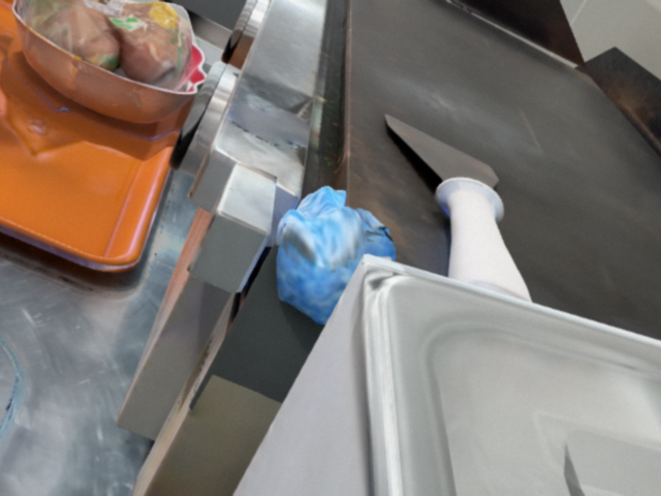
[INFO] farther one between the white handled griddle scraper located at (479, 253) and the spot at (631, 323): spot at (631, 323)
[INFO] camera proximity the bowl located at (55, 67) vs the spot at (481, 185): spot at (481, 185)
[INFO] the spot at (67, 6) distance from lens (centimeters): 89
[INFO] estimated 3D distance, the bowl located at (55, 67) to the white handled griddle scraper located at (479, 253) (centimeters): 60
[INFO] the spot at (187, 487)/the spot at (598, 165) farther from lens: spot at (598, 165)
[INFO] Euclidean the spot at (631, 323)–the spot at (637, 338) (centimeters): 19
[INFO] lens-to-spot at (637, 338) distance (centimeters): 30
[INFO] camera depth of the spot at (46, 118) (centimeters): 87
